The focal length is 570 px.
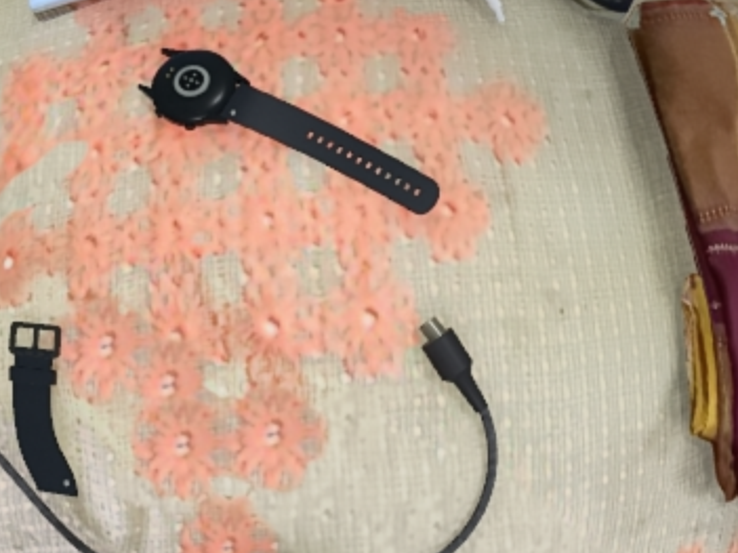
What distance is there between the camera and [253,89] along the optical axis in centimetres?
27.8

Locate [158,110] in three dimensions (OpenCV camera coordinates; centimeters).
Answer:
(-10.6, -8.6, 27.1)

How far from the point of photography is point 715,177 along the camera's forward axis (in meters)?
0.291

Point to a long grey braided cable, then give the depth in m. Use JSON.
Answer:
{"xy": [448, 364], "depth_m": 0.262}

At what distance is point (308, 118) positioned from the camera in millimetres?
285

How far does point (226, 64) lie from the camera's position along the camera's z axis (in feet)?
0.912

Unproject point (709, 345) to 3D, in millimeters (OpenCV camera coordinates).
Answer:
(196, 38, 287)

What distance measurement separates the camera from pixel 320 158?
11.16 inches

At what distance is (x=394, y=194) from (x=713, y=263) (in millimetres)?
185

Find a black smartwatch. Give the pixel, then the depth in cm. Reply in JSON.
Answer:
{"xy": [215, 97], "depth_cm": 27.2}

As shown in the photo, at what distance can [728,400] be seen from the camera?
0.911 ft

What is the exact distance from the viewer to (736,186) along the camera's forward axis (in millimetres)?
293

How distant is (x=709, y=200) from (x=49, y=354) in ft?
1.187

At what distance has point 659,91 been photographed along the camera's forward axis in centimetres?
29.6

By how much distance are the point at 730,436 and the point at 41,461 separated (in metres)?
0.369
